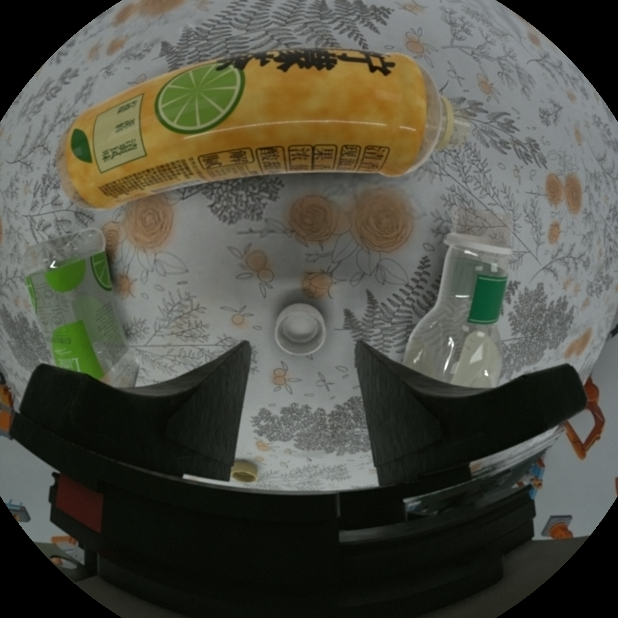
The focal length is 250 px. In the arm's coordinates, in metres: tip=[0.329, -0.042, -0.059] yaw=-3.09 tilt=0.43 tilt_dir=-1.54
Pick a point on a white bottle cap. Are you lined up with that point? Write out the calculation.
White bottle cap: at (306, 338)
Going straight down, the gripper lands at: (301, 315)
Offset right in the picture ≈ 0.003 m
Offset up in the picture ≈ -0.017 m
Picture right, in the arm's axes = (cos(yaw), sin(yaw)) = (cos(-3.09), sin(-3.09)) = (-0.999, -0.052)
Picture up, in the arm's axes = (-sin(yaw), cos(yaw)) = (0.052, -0.999)
Move = offset right * picture right + offset up * picture up = 0.003 * (-0.999, -0.052) + (-0.017) * (0.052, -0.999) = (-0.004, 0.017) m
New position = tip + move = (0.329, -0.042) + (-0.004, 0.017) = (0.325, -0.025) m
Length of the move = sqrt((-0.004)^2 + 0.017^2) = 0.017 m
Lined up (within 0.02 m)? 0.017 < 0.02, so yes
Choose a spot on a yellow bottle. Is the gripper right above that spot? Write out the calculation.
Yellow bottle: at (233, 124)
Going straight down, the gripper lands at: (301, 315)
Offset right in the picture ≈ -0.025 m
Offset up in the picture ≈ 0.100 m
Picture right, in the arm's axes = (cos(yaw), sin(yaw)) = (cos(-3.09), sin(-3.09)) = (-0.999, -0.052)
Picture up, in the arm's axes = (-sin(yaw), cos(yaw)) = (0.052, -0.999)
Move = offset right * picture right + offset up * picture up = -0.025 * (-0.999, -0.052) + 0.100 * (0.052, -0.999) = (0.030, -0.099) m
New position = tip + move = (0.329, -0.042) + (0.030, -0.099) = (0.359, -0.141) m
Length of the move = sqrt(0.030^2 + (-0.099)^2) = 0.103 m
Lined up (within 0.02 m)? 0.103 >= 0.02, so no
